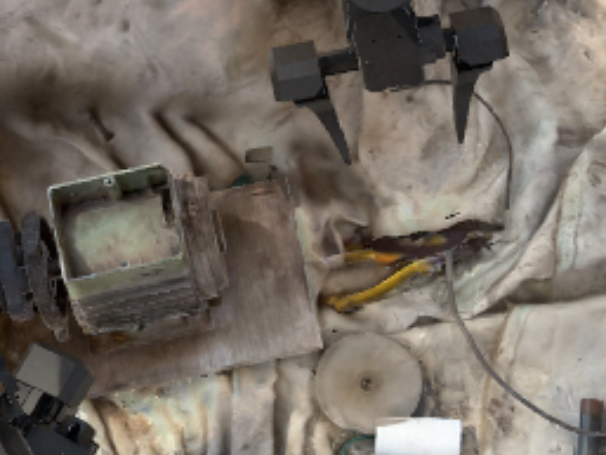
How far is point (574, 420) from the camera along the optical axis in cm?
335.3

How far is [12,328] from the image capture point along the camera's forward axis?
3.415m

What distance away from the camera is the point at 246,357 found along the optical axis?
337.1 centimetres

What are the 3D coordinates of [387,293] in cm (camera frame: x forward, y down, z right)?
(340.6, 5.8, 7.5)

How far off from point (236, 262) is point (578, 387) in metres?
0.319

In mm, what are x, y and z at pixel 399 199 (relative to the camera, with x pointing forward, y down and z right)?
(3418, -25, 86)

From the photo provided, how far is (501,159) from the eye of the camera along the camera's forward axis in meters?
3.440

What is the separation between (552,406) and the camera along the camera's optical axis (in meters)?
3.351

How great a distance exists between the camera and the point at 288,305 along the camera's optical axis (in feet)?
11.097

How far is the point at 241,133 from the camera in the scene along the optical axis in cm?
345.1

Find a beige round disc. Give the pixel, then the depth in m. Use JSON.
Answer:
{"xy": [352, 361], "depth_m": 3.380}

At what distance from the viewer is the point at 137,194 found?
130.44 inches
